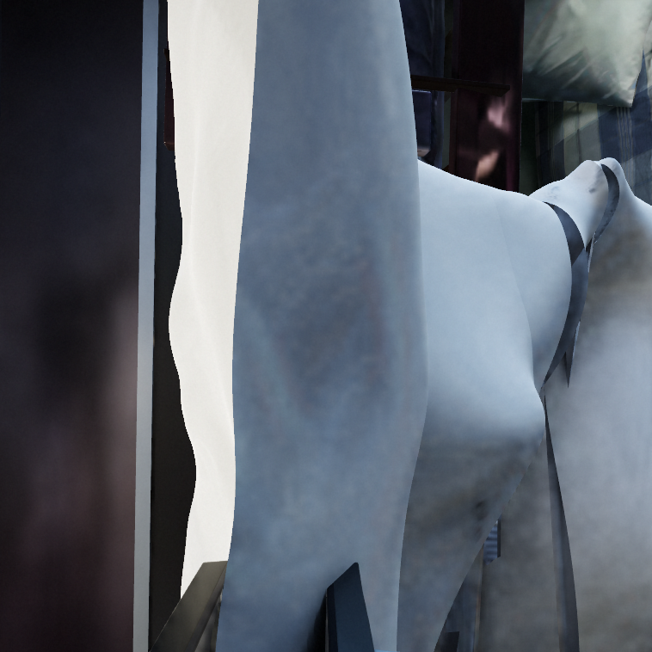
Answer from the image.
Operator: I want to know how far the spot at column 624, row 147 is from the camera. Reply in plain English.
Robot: Along the camera's viewing axis, the spot at column 624, row 147 is 123.2 cm out.
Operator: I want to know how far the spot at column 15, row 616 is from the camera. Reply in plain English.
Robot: Along the camera's viewing axis, the spot at column 15, row 616 is 149.3 cm out.
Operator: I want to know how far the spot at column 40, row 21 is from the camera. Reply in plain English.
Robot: Along the camera's viewing axis, the spot at column 40, row 21 is 149.3 cm out.
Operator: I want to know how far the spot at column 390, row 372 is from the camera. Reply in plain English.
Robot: Along the camera's viewing axis, the spot at column 390, row 372 is 10.2 cm out.
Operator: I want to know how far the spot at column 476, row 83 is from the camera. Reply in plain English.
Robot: Along the camera's viewing axis, the spot at column 476, row 83 is 50.2 cm out.
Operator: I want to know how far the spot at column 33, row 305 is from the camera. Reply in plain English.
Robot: Along the camera's viewing axis, the spot at column 33, row 305 is 149.6 cm out.
